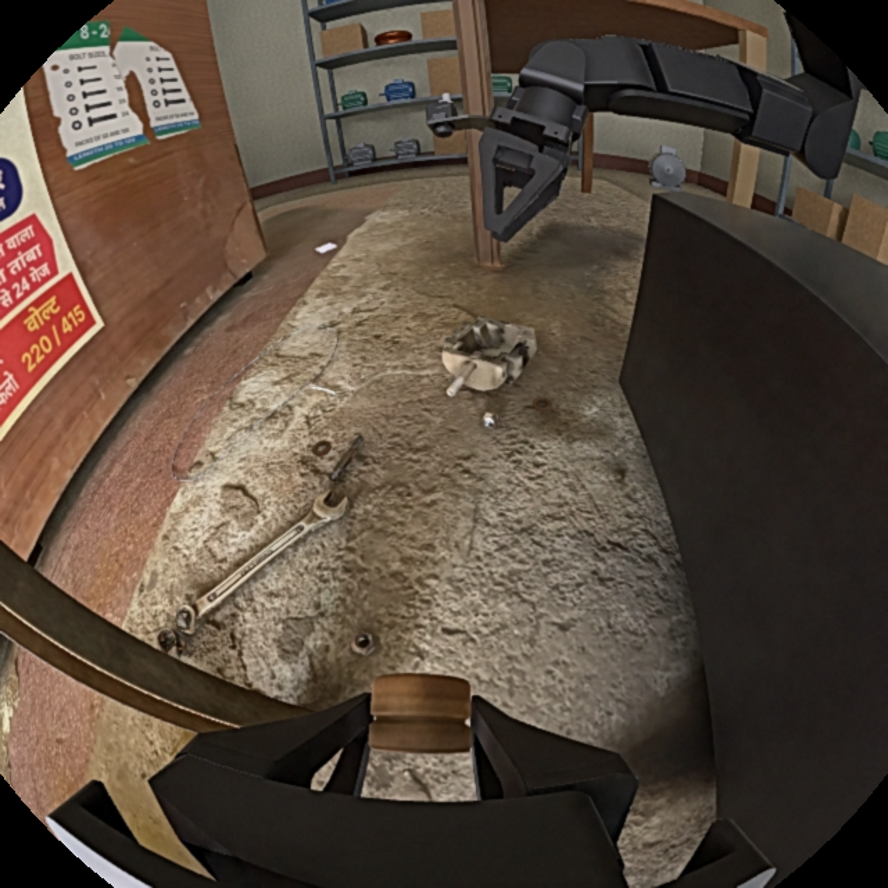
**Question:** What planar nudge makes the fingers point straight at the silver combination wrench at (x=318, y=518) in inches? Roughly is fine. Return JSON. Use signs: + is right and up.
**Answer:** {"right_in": -4, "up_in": 2}

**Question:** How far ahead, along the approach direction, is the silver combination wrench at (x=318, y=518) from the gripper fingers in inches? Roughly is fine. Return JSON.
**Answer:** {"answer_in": 9}

